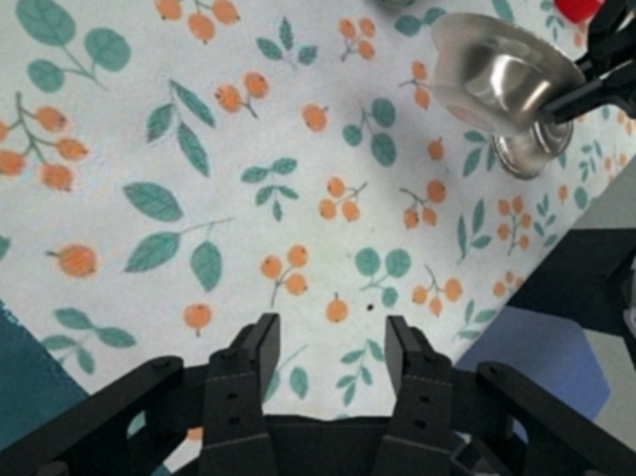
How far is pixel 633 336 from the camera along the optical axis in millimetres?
525

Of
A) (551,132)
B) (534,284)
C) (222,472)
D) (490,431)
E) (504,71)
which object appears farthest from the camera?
(534,284)

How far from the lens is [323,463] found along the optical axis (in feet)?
0.22

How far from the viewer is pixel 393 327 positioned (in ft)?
0.43

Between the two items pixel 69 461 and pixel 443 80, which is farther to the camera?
pixel 443 80

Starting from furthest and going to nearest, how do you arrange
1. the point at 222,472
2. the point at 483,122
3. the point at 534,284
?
the point at 534,284 > the point at 483,122 > the point at 222,472

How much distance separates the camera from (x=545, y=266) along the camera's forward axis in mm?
627

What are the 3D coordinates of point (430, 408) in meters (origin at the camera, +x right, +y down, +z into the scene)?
(0.026, 0.038, 0.073)

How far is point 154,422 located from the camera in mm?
100

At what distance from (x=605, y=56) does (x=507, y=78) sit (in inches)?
2.47

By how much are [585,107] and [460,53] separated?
9.4 centimetres

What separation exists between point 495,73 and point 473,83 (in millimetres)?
15

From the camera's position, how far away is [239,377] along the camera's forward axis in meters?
0.09

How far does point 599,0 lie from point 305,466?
0.65m

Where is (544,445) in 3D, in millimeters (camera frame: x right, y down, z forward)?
(53, 48, 74)

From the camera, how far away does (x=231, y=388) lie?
0.08 m

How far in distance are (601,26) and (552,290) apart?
55.1 cm

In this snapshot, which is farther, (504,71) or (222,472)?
(504,71)

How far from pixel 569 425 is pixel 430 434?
0.120ft

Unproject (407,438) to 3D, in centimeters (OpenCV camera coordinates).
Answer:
(1.8, 3.9, 6.4)

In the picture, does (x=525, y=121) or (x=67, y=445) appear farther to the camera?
(x=525, y=121)

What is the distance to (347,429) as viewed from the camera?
75 millimetres

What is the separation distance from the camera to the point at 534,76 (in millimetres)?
226
